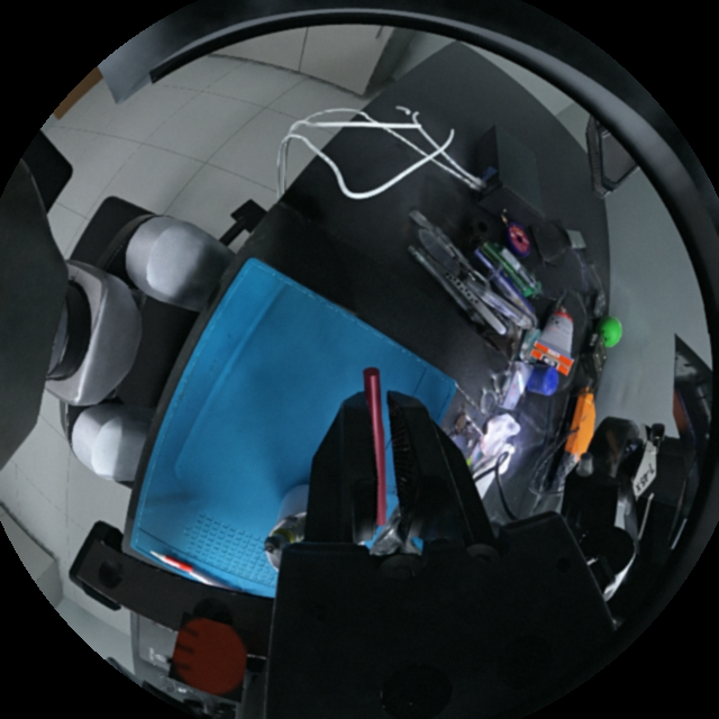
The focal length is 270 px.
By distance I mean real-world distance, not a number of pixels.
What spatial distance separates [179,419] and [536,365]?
40.5 centimetres

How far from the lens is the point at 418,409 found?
73 mm

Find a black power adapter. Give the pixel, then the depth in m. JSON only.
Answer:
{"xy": [497, 164], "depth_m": 0.257}

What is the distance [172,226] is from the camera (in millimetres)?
208

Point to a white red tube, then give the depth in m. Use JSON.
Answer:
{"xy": [551, 349], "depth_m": 0.286}

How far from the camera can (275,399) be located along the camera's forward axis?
214 mm

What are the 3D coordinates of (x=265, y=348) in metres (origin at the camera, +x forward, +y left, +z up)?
(0.212, 0.076, 0.009)

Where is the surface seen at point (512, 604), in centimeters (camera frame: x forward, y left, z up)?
(1.5, -1.5, -2.3)

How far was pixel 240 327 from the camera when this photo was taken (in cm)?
20.6

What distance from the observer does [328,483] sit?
5.7 cm

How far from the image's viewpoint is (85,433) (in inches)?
6.94

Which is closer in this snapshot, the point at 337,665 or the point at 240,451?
the point at 337,665

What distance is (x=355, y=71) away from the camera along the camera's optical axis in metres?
0.79

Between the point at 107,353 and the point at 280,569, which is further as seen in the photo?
the point at 107,353

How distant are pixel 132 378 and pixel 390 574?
58.0 centimetres

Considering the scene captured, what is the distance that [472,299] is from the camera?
28.1 centimetres

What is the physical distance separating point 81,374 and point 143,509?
0.14 metres

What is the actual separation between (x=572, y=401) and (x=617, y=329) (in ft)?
0.57

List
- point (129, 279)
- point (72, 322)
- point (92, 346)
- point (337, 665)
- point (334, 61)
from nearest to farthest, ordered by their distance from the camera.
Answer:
1. point (337, 665)
2. point (72, 322)
3. point (92, 346)
4. point (129, 279)
5. point (334, 61)

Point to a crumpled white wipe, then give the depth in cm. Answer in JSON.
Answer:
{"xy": [495, 431], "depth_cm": 29.4}
